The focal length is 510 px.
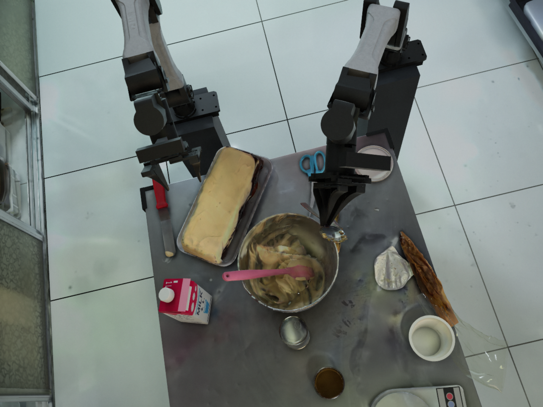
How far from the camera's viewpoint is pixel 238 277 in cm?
108.9

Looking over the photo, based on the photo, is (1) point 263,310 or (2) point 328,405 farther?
(1) point 263,310

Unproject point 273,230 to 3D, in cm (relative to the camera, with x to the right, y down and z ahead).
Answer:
(0.6, 6.4, 121.5)

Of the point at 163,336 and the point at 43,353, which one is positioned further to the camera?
the point at 43,353

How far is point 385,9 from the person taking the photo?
1019mm

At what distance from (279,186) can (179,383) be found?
1.835 ft

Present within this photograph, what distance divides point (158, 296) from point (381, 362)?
1.900 feet

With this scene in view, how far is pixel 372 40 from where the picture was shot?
984mm

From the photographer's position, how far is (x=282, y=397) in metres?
1.192

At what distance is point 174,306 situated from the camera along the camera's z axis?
1.097m

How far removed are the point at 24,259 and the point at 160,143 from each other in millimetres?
1446

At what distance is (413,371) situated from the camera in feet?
3.870

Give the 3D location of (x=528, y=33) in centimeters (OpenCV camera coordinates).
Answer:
(108.7, -71.8, 214.8)

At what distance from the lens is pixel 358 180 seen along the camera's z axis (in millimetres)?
929

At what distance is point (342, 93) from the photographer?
3.077ft

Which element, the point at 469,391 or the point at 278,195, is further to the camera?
the point at 278,195

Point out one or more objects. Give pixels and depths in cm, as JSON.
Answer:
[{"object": "silver tin can", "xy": [300, 332], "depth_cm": 114.2}, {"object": "cake", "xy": [201, 232], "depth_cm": 128.5}, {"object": "steel spoon", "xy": [326, 232], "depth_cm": 98.4}, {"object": "empty white plastic tub", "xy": [427, 334], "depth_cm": 120.2}, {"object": "crumpled whitish wrapper", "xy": [394, 273], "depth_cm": 125.9}]

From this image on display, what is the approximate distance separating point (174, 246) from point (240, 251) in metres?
0.292
